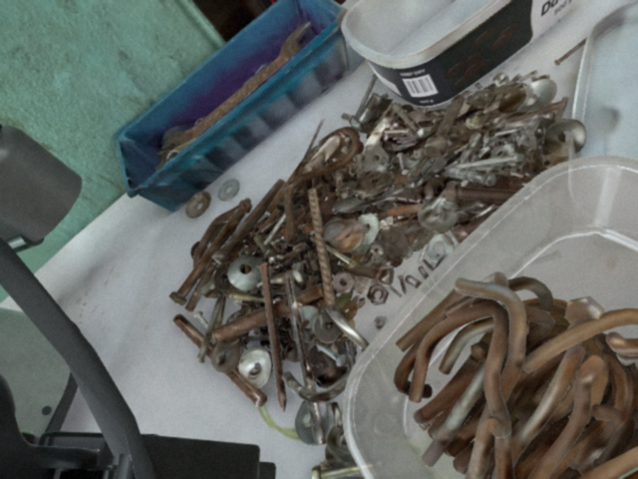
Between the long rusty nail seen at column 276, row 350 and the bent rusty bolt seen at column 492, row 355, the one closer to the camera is the bent rusty bolt.
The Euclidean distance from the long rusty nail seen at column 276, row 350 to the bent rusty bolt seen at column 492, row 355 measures 18.2 centimetres.
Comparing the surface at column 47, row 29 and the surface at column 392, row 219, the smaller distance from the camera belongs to the surface at column 392, row 219.
